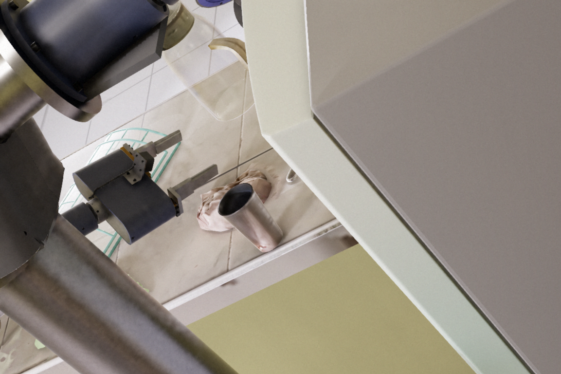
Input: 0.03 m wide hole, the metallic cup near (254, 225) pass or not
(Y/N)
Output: N
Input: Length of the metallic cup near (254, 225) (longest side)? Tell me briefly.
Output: Roughly 0.11 m.
